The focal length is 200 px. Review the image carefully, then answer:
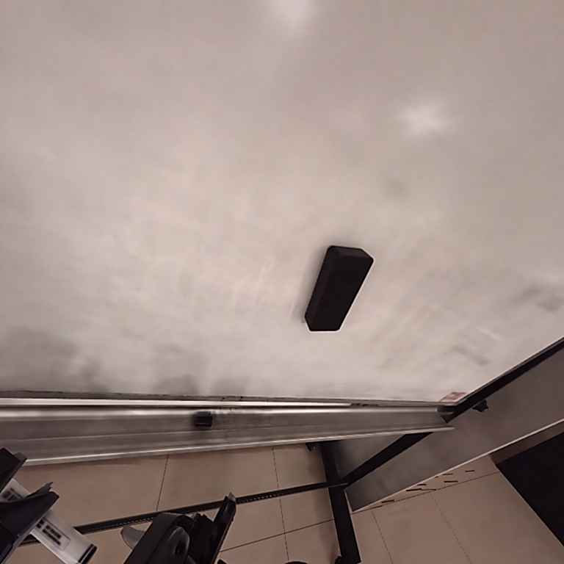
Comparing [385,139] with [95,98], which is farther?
[385,139]

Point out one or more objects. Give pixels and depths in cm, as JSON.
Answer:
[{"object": "white marker", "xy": [59, 532], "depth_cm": 18.1}, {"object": "eraser", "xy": [343, 286], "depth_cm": 24.3}]

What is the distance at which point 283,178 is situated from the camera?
0.187m

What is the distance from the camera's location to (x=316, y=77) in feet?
0.496

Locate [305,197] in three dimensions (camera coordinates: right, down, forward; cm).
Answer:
(2.4, -8.7, 20.1)

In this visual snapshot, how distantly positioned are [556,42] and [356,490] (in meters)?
1.776

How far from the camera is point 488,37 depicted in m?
0.157

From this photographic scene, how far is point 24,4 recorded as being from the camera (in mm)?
111

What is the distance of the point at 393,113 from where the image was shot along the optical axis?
17.4cm

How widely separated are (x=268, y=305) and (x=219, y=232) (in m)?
0.121

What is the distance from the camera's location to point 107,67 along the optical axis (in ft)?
0.425

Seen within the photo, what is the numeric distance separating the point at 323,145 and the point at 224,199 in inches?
4.08

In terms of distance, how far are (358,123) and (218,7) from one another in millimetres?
123

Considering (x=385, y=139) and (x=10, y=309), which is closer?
(x=385, y=139)

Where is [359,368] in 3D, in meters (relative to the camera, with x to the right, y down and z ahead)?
(0.172, 0.192, 0.435)

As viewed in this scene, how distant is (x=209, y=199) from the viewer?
0.186 m

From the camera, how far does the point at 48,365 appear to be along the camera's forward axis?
0.265m

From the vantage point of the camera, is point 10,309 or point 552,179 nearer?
point 10,309
